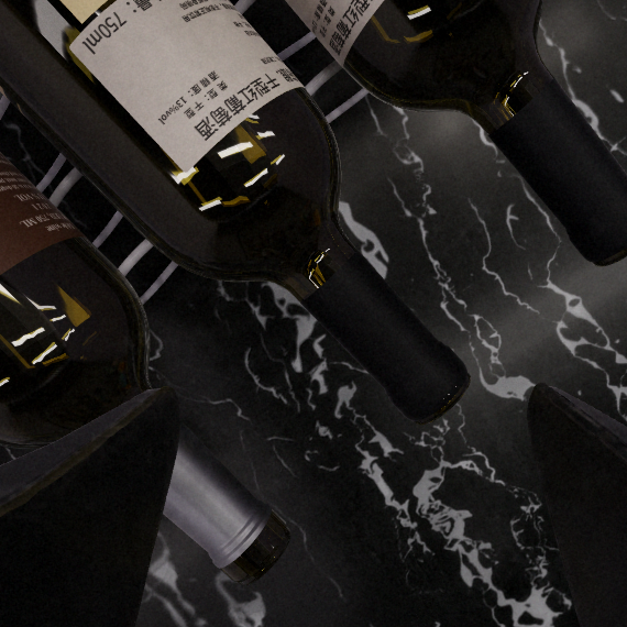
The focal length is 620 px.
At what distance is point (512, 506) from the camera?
383 mm

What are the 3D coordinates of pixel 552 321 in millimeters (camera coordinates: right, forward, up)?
(148, 370, -6)

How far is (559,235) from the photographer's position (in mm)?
365

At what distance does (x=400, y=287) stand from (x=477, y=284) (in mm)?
47

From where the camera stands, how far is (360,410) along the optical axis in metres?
0.38

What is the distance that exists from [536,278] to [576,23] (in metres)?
0.15

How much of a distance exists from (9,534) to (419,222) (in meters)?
0.31

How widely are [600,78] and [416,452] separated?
24.6cm

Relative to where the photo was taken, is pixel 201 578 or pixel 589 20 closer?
pixel 589 20

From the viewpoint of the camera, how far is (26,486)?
0.309 feet

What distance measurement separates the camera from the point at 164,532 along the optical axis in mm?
386

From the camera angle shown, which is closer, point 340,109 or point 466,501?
point 340,109

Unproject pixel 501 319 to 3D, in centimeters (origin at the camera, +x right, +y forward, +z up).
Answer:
(11.6, 37.0, -0.4)

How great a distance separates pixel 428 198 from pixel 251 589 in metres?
0.27

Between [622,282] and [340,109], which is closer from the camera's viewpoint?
[340,109]

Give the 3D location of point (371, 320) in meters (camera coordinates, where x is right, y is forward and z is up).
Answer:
(0.021, 0.214, -0.003)

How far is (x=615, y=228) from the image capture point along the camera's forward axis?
20.8cm

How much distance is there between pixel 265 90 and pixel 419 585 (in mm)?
325

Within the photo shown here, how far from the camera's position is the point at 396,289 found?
14.53 inches

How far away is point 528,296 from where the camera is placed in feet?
1.21

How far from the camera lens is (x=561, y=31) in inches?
13.89
